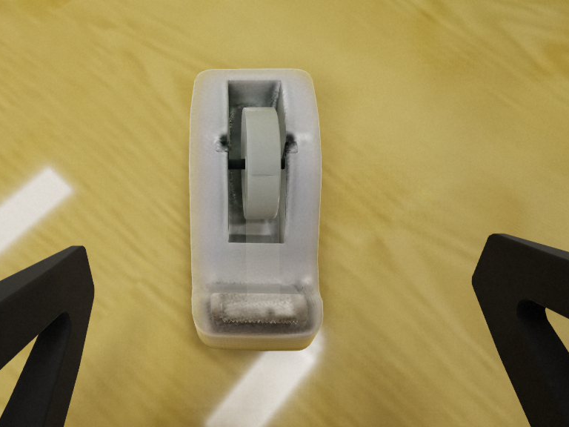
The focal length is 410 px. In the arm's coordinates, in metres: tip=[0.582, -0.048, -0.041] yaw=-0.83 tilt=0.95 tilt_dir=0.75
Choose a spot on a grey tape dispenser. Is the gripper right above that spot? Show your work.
Grey tape dispenser: pixel (244, 247)
Going straight down, the gripper lands at: (264, 305)
Offset right in the picture ≈ -0.006 m
Offset up in the picture ≈ 0.026 m
Picture right, in the arm's axes = (cos(yaw), sin(yaw)) = (cos(-0.83), sin(-0.83)) = (0.675, -0.738)
Picture up, in the arm's axes = (-sin(yaw), cos(yaw)) = (0.738, 0.675)
Move = offset right × picture right + offset up × picture up = -0.006 × (0.675, -0.738) + 0.026 × (0.738, 0.675) = (0.015, 0.022) m
Goal = tip + move = (0.582, -0.048) + (0.015, 0.022) = (0.597, -0.026) m
Length of the move = √(0.015² + 0.022²) = 0.027 m
Lined up (within 0.02 m)? 0.027 ≥ 0.02, so no
